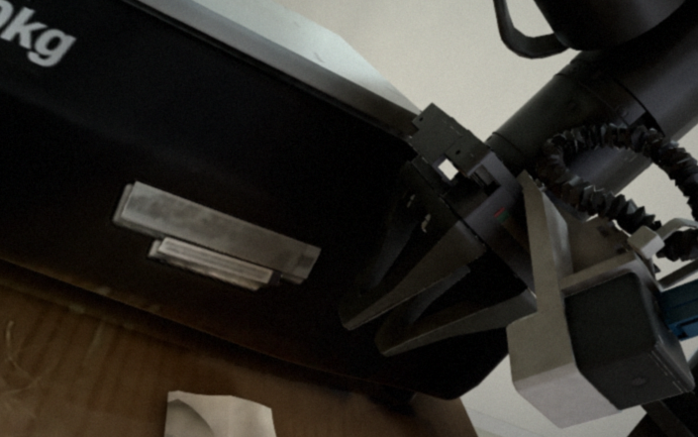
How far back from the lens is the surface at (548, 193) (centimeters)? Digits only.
24.2
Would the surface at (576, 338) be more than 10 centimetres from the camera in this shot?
Yes.
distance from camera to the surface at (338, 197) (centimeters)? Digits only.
35.0
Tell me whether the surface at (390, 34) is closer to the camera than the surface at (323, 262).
No.
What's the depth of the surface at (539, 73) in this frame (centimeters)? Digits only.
202.1
